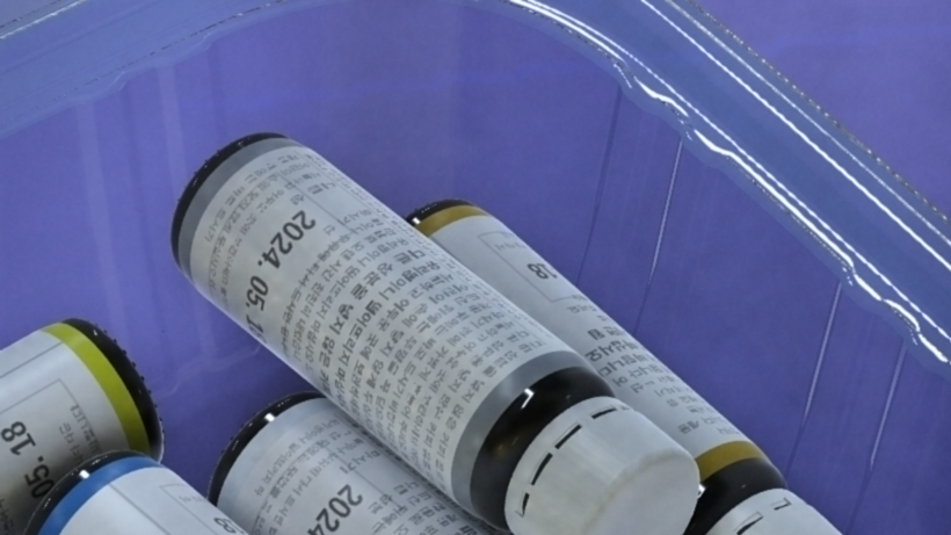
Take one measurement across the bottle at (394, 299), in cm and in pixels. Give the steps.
True span ≈ 2.3 cm
Edge pixels: (322, 392), (437, 245)
Span in pixels = √((437 − 322)² + (392 − 245)²) = 187 px
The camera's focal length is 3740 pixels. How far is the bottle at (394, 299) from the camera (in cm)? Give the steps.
Distance = focal length × true span / span in pixels = 3740 × 2.3 / 187 = 46.0 cm
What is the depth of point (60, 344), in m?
0.473
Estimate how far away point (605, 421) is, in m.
0.447
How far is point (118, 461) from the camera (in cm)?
46.1
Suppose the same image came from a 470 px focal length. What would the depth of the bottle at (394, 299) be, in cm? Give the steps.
Distance = focal length × true span / span in pixels = 470 × 2.3 / 187 = 5.8 cm
